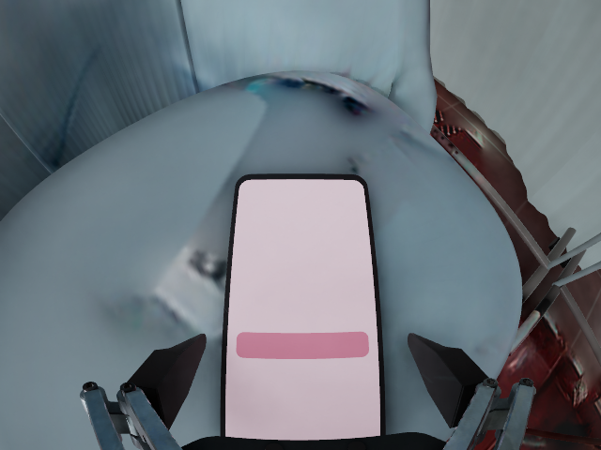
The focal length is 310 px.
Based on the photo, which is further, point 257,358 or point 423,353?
point 257,358

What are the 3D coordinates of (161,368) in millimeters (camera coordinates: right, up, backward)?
(-50, -52, -97)

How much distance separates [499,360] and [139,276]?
0.239m

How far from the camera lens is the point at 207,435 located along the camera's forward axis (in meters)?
0.138

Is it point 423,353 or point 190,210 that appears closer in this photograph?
point 423,353

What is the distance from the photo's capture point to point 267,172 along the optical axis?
0.212m

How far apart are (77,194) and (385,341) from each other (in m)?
0.249

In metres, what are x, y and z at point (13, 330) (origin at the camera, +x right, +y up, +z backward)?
(-0.218, -0.080, -0.153)

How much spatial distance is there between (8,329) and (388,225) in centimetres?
29.5

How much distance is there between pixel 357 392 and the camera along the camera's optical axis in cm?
14.2

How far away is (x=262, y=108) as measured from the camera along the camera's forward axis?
0.241m

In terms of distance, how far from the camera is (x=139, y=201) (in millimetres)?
202

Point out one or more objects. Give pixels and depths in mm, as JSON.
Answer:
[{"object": "smartphone", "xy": [328, 383], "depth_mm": 144}]

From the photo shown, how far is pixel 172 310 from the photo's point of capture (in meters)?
0.169

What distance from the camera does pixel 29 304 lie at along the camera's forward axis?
0.164 m

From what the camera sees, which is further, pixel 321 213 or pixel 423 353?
pixel 321 213

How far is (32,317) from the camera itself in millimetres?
160

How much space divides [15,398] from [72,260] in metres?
0.121
